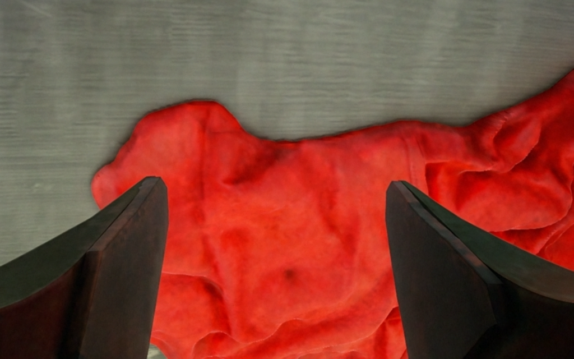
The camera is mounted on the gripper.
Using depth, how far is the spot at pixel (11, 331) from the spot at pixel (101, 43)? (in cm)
My estimate is 17.0 centimetres.
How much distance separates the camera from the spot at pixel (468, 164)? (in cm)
Somewhere near 26.8 centimetres.
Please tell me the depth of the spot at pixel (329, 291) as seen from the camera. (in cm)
I'd say 27.2 centimetres.
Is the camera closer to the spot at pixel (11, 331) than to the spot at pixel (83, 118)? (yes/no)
Yes
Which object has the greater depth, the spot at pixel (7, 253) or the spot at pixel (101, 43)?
The spot at pixel (7, 253) is the farther one.
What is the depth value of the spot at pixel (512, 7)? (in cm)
About 26.8 centimetres.
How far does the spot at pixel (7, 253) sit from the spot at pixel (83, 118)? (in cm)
Straight line: 8.1 centimetres.
